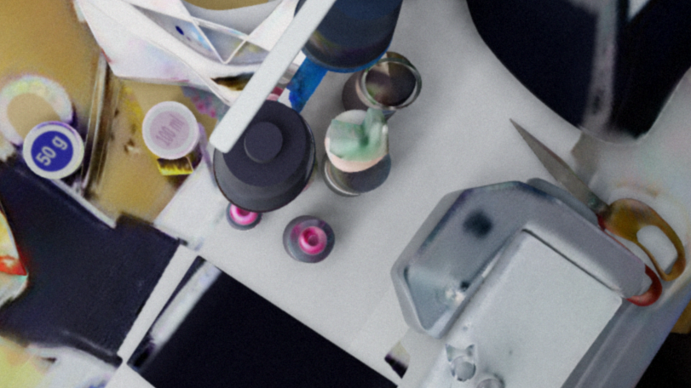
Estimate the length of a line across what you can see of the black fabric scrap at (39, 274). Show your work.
Real size ≈ 16.4 cm
Edges: (5, 339), (78, 201)
Size in the image = √((78 − 5)² + (339 − 201)²) = 156 px
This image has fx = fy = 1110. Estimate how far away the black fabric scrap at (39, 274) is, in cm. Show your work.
Distance = focal length × real size ÷ size in the image = 1110 × 16.4 ÷ 156 = 116.7 cm
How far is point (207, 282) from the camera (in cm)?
119.8
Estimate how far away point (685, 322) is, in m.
1.532
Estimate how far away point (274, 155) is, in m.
0.767
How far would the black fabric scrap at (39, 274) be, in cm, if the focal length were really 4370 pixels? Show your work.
Distance = focal length × real size ÷ size in the image = 4370 × 16.4 ÷ 156 = 459.4 cm
